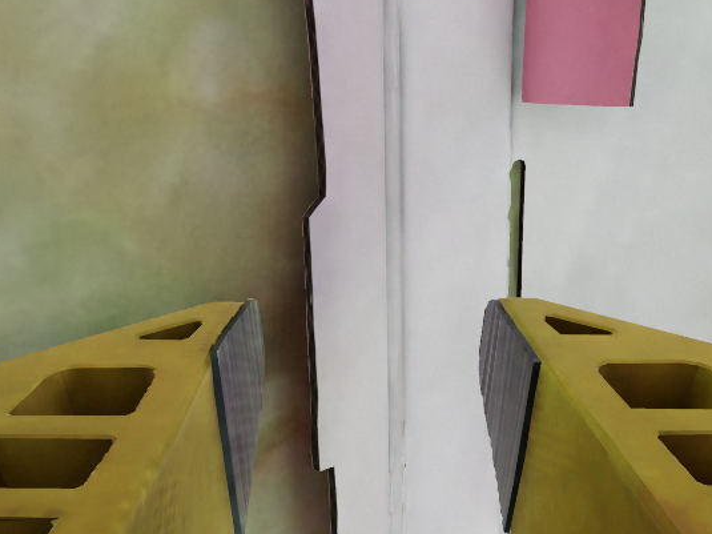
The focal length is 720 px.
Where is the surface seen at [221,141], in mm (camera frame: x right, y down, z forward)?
(-20, -18, 104)

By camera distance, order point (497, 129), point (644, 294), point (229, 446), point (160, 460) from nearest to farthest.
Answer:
point (160, 460) < point (229, 446) < point (497, 129) < point (644, 294)

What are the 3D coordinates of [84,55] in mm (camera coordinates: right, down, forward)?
(-35, -27, 91)

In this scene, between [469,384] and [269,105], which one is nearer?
[269,105]

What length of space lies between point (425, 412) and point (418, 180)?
0.044 meters

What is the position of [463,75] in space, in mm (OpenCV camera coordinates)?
(19, -34, 127)

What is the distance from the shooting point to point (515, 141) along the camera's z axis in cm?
13.8

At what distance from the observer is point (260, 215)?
0.111m

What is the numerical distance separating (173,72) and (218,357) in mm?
46

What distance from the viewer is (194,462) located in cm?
6.5

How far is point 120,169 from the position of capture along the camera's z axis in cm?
9.6

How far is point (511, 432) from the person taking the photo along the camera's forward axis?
8.0cm

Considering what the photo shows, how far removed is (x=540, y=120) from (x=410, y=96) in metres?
0.035

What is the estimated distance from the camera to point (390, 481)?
5.26 inches

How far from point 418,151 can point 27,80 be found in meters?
0.063

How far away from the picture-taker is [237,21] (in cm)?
10.2

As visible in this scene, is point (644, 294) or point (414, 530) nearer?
point (414, 530)

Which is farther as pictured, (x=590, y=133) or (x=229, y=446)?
(x=590, y=133)

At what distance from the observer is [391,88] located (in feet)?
0.383

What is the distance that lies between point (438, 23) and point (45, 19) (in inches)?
2.48

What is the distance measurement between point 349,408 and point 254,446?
0.025m

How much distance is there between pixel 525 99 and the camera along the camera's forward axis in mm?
134

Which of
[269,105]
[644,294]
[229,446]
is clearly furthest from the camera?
[644,294]
